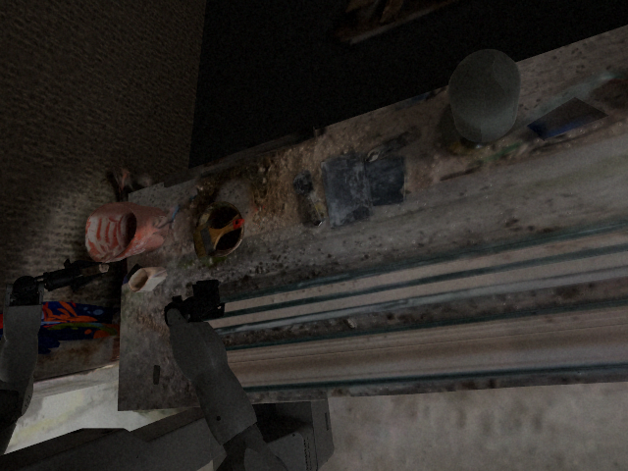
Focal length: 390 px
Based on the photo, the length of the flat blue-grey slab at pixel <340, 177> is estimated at 20.3 centimetres.
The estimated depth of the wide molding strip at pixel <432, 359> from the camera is 107.1 centimetres.
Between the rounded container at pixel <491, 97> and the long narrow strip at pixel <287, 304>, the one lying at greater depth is the long narrow strip.
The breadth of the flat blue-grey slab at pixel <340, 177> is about 13.5 centimetres.
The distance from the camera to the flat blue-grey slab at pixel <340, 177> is 125.1 centimetres.
